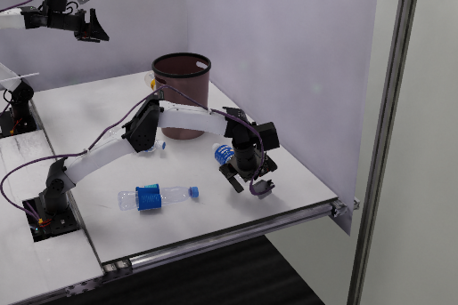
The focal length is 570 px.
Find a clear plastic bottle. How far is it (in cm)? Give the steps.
Location: (167, 196)
Endpoints: (118, 202), (194, 190)
Span in pixels = sqrt((194 - 118)**2 + (202 - 190)**2) = 77 px
True span ~ 21.9 cm
Distance = focal length * true span / span in pixels = 570 * 21.9 / 77 = 162.1 cm
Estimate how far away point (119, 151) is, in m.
1.482
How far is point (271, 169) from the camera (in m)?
1.603
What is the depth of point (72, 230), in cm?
153.4
